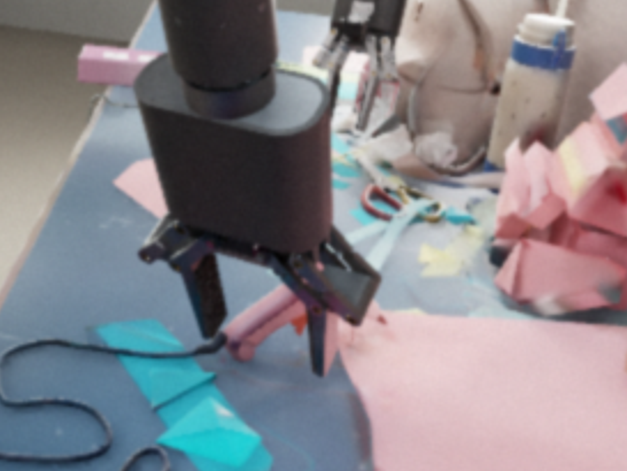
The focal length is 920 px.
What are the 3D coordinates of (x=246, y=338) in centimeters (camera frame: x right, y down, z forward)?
(-5.0, 7.7, 69.0)

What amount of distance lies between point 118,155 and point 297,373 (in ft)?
1.61

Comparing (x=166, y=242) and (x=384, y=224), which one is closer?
(x=166, y=242)

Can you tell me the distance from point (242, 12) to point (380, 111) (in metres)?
0.89

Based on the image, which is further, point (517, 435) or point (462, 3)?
point (462, 3)

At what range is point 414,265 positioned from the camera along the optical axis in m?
0.91

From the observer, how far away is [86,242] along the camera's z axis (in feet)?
2.81

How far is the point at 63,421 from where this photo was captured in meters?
0.61

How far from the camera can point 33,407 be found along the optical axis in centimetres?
61.5

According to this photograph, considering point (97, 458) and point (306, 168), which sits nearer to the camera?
point (306, 168)

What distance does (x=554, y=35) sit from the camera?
105.1 centimetres

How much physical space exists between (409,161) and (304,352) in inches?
18.85

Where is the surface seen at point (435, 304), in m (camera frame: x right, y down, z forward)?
(0.110, 0.062, 0.835)

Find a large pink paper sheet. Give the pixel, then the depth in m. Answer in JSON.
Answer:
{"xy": [568, 421], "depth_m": 0.670}

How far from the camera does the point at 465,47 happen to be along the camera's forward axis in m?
1.16

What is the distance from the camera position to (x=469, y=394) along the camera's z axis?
0.70 metres

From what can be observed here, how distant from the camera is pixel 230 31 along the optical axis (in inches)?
14.15

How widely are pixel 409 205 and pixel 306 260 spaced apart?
1.924ft
